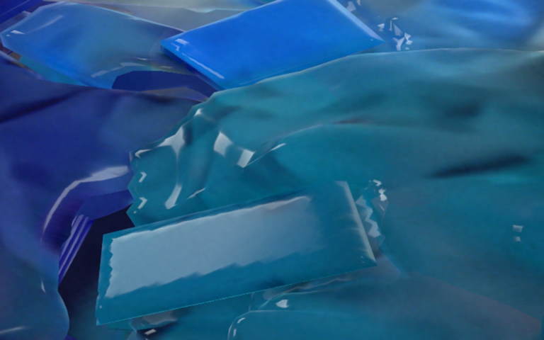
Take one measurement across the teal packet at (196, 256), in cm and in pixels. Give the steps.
True size ≈ 7.0 cm
Edge pixels: (99, 278), (361, 221)
Size in the image = √((361 - 99)² + (278 - 221)²) = 268 px
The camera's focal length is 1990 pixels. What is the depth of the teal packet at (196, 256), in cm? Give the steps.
Distance = focal length × true size / size in the image = 1990 × 7.0 / 268 = 52.0 cm
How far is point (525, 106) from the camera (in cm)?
56.7
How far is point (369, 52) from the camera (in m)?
0.60
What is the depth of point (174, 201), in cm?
54.1
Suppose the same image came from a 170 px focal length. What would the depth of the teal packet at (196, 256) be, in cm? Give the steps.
Distance = focal length × true size / size in the image = 170 × 7.0 / 268 = 4.4 cm
